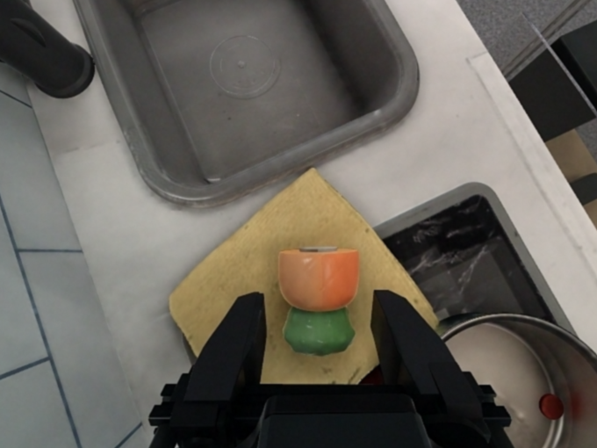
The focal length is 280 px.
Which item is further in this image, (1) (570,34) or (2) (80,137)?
(1) (570,34)

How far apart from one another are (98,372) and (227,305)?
2.71 inches

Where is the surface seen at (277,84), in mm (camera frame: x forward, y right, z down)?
(242, -18, -122)

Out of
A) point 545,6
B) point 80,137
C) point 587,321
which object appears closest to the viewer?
point 587,321

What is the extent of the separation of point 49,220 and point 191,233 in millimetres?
73

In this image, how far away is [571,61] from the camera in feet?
1.550

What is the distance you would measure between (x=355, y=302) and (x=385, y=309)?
0.141ft

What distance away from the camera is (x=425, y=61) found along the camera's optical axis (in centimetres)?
17.2

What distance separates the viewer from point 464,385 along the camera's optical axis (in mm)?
76

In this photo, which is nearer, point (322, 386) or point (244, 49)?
point (322, 386)

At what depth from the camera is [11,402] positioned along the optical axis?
0.108 metres

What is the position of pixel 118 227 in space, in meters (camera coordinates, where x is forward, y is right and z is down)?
(0.170, -0.105, 0.001)

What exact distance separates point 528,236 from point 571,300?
0.041m

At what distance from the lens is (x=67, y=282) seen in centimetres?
15.1

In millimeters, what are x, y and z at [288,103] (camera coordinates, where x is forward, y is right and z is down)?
(240, -8, -105)

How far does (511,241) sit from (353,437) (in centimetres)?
15.7

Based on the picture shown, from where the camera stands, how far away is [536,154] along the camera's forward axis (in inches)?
6.37

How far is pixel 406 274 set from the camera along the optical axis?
14.6 centimetres

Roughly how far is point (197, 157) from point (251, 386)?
0.197 meters

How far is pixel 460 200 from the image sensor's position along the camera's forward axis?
0.157 m

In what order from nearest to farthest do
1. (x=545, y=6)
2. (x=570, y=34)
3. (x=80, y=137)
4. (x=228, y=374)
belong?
(x=228, y=374) → (x=80, y=137) → (x=570, y=34) → (x=545, y=6)

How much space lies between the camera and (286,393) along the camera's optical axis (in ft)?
0.280

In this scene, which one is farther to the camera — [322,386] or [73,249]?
[73,249]
